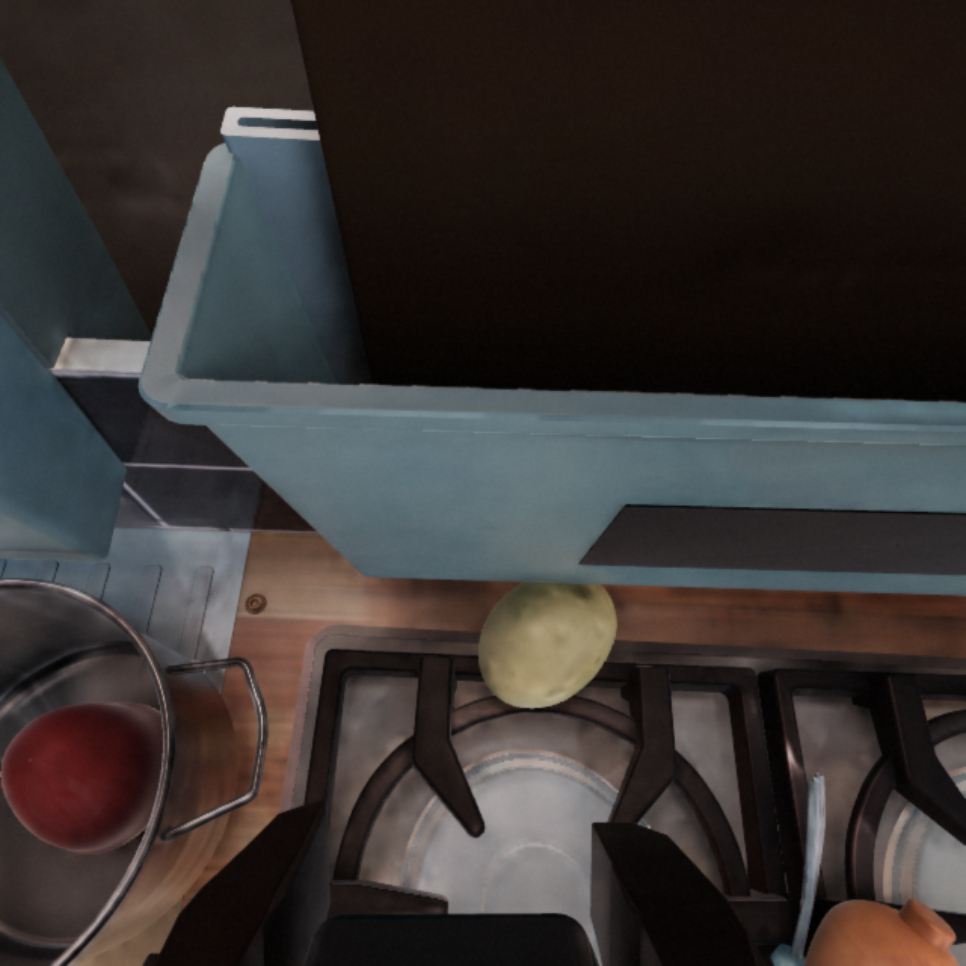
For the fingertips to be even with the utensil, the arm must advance 3.4 cm.
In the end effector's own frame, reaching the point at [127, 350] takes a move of 8.2 cm left, 10.3 cm up and 3.5 cm forward.
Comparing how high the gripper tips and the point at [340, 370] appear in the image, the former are lower.
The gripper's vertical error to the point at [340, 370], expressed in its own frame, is 9.8 cm up.
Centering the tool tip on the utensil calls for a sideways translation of 8.8 cm right.
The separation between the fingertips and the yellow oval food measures 5.1 cm.
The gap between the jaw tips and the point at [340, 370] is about 10.4 cm.
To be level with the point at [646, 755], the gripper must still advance 5.2 cm.
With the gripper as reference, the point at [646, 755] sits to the right.
